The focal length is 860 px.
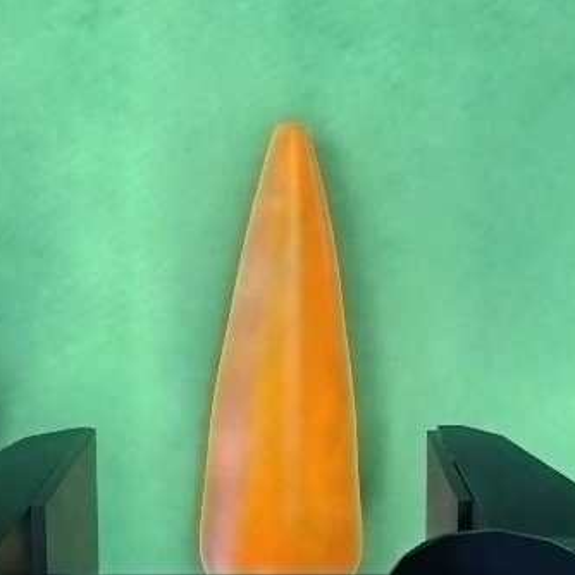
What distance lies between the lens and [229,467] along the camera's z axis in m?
0.150

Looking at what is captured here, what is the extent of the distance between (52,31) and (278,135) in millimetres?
50

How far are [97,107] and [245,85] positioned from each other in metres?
0.029

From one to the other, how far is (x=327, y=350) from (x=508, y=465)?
0.047 meters

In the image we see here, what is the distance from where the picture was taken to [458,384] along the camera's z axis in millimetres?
172

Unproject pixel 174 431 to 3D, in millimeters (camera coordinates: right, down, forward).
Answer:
(-23, 29, 175)

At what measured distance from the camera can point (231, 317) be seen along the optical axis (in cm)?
15.8

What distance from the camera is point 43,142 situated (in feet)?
0.560

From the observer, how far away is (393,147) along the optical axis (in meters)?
0.168

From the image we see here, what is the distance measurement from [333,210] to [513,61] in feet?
0.151

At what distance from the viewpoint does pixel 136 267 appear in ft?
0.566

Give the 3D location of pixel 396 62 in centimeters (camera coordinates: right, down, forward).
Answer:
(2.1, -4.4, 16.7)

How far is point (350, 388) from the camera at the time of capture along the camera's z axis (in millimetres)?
157

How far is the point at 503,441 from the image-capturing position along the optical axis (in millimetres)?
125
